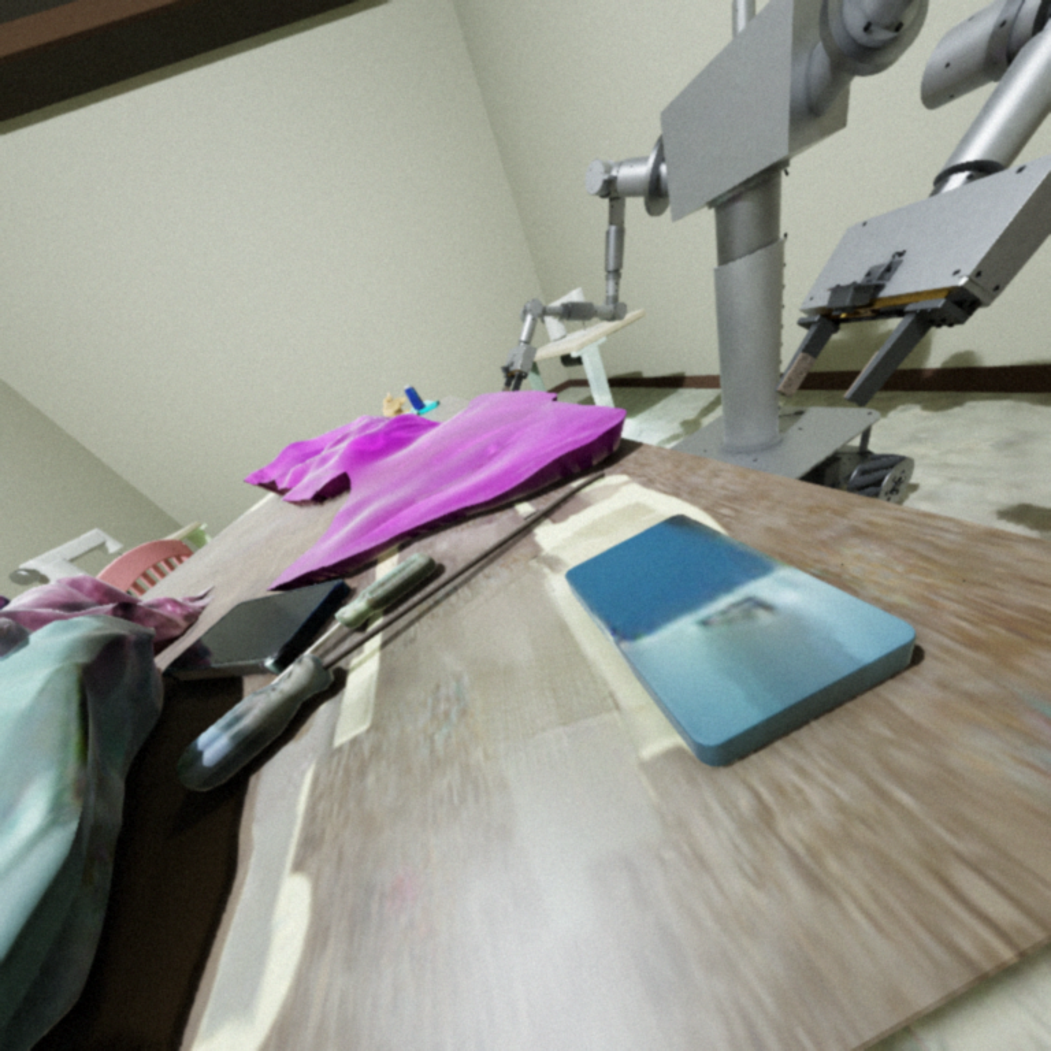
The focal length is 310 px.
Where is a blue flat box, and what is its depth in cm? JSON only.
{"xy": [713, 664], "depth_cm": 10.4}
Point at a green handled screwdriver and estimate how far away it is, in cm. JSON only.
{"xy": [423, 565], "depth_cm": 23.6}
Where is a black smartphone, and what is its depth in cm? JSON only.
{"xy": [260, 626], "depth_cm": 26.5}
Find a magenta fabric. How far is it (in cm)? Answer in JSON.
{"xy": [465, 476], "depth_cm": 36.9}
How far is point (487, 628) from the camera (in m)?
0.18
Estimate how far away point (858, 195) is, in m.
1.28
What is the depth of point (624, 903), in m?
0.08
